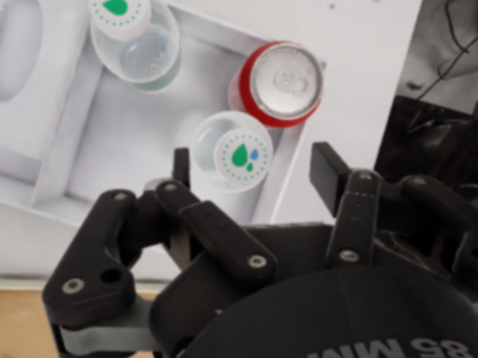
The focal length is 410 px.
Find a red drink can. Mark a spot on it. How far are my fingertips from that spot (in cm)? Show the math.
Where the fingertips would meet: at (249, 158), depth ≈ 20.9 cm
Red drink can: at (280, 101), depth ≈ 30.2 cm
Forward = object depth − fingertip depth = 30.2 − 20.9 = 9.3 cm
Right of the fingertips ≈ 3.1 cm
Down from the fingertips ≈ -4.6 cm
Total distance = √(forward² + right² + down²) = √(9.3² + 3.1² + (-4.6)²) = 10.8 cm
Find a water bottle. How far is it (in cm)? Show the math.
Location: (157, 61)
Edge pixels: (106, 66), (177, 26)
Apparent size = √((177 − 106)² + (66 − 26)²) = 81 px
True size ≈ 5.6 cm
Depth = focal length × true size ÷ apparent size = 410 × 5.6 ÷ 81 = 28.3 cm
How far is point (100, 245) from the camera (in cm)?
12.5
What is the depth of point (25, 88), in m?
0.330
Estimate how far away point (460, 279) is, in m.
0.119
